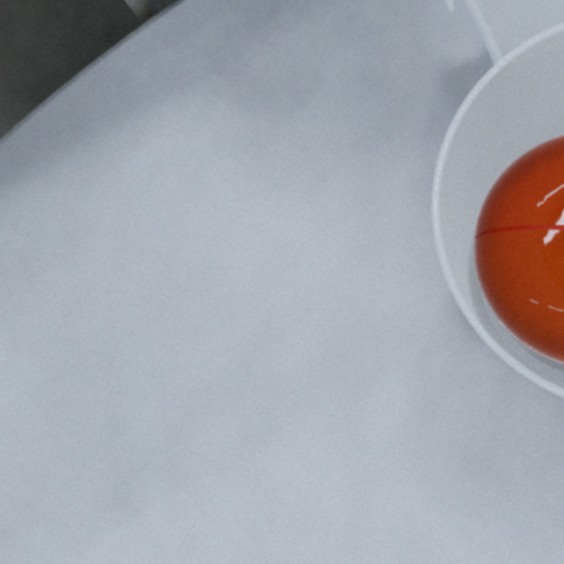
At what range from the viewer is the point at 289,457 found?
0.32 metres

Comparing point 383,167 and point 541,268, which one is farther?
point 383,167

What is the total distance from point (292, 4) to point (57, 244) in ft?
0.33

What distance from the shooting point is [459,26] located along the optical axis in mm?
327

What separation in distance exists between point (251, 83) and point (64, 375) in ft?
0.33

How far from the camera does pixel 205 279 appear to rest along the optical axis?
327mm

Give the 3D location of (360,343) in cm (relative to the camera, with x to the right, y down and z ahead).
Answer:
(2.2, 1.7, 31.8)

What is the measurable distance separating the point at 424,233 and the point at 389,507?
0.07m

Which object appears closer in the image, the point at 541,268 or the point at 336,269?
the point at 541,268

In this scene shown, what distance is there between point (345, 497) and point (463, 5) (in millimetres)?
143

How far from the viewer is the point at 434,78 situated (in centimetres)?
32.6

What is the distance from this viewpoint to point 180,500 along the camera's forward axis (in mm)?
319

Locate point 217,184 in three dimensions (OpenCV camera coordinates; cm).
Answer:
(-1.9, -2.8, 33.1)

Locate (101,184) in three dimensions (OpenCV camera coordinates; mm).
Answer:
(-54, -29, 336)

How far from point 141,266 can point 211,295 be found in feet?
0.07

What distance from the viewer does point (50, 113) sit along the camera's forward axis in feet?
1.12

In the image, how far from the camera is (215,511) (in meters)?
0.32

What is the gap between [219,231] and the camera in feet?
1.08

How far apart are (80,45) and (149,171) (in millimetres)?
847

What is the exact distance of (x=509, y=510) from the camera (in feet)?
1.00
